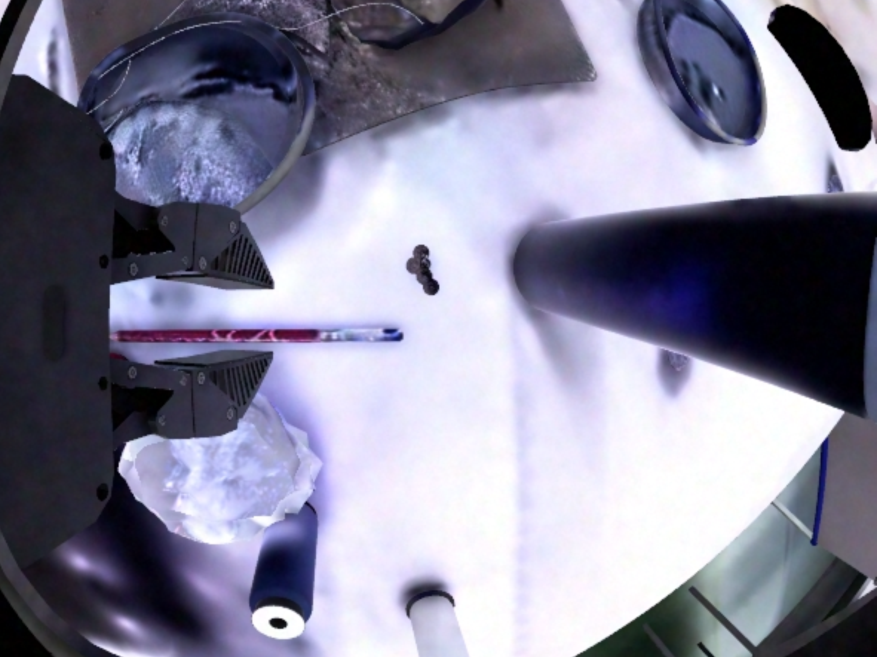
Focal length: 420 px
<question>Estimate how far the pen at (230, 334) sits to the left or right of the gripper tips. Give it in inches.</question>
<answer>1.2 in left</answer>
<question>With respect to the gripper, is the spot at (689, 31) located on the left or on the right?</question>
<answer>right</answer>
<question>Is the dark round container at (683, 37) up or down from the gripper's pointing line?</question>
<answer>up</answer>
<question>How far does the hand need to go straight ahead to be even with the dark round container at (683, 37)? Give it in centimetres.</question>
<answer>7.6 cm</answer>
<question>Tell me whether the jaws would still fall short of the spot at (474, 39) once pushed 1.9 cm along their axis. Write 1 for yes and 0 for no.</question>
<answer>1</answer>
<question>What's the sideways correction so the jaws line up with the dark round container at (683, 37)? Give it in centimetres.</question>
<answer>32.4 cm right</answer>
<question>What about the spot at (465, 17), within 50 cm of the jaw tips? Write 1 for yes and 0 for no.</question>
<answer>1</answer>
